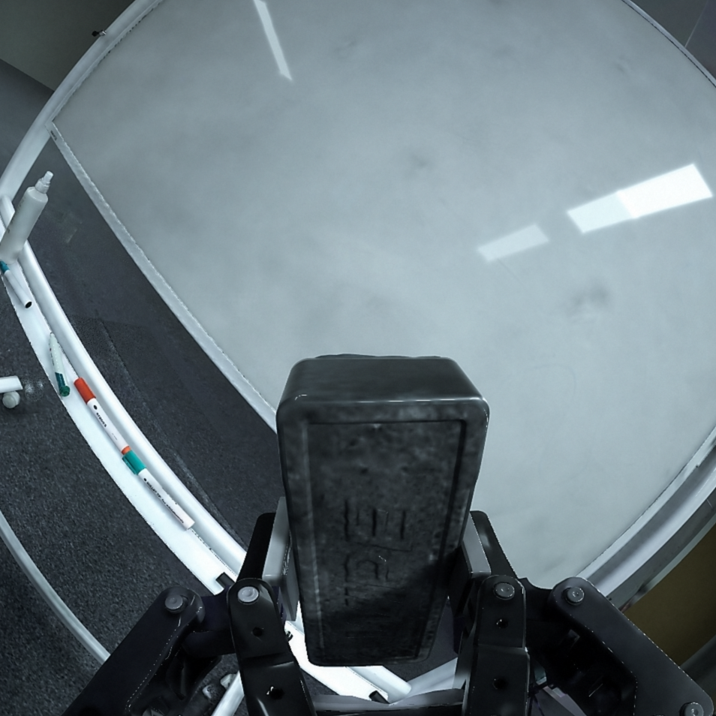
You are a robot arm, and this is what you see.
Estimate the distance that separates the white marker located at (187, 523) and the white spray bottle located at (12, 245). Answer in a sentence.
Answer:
The distance is about 56.7 centimetres.
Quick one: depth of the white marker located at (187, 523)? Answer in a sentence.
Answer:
It's roughly 46.2 centimetres from the lens.
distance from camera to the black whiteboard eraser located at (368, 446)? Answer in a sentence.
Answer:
It's roughly 8.7 centimetres from the lens.
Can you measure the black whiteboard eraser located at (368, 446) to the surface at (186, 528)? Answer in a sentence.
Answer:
I'd say 49.7 centimetres.
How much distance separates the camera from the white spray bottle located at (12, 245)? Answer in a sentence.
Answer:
The white spray bottle located at (12, 245) sits about 45.9 centimetres away.
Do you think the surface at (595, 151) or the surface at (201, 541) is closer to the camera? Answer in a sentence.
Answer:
The surface at (595, 151) is nearer the lens.
